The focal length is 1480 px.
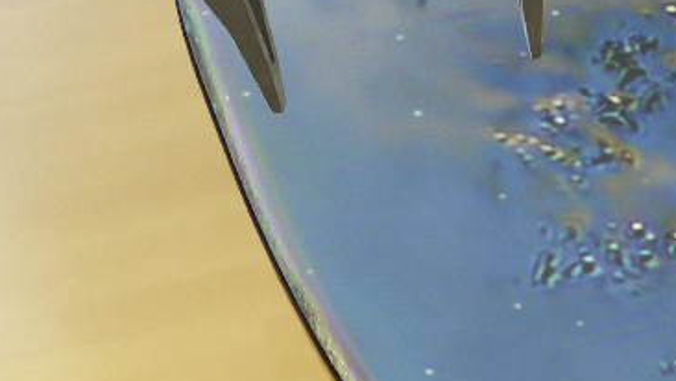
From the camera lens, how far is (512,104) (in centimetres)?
55.1

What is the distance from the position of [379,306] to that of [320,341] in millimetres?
24

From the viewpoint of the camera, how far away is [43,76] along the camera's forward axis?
3.652ft

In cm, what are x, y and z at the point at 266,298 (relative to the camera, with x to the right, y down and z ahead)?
(-4.9, 7.4, 101.7)

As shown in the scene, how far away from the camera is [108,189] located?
1.067 metres

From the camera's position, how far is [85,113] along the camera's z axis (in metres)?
1.095

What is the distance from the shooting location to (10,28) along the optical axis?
1.135m

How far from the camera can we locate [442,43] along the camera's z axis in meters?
0.564

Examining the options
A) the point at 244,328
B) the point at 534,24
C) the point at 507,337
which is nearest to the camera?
the point at 534,24

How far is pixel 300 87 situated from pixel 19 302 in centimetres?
53.3

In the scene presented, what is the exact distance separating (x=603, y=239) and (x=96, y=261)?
581mm

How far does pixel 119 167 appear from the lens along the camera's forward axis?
1.073 meters

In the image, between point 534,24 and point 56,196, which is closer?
point 534,24

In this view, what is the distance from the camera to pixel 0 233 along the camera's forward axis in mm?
1063

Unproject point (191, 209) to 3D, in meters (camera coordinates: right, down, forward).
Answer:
(-0.104, 0.014, 1.052)

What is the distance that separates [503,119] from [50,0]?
66.6cm

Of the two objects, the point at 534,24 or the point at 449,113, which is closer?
the point at 534,24

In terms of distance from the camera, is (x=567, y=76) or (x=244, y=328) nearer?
(x=567, y=76)

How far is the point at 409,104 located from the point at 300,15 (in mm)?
57

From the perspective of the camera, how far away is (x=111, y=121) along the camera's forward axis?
1.090 meters

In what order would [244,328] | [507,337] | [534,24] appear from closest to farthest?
[534,24], [507,337], [244,328]

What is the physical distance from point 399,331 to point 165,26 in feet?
2.094

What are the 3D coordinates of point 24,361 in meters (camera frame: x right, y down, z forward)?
(-0.214, 0.117, 1.020)
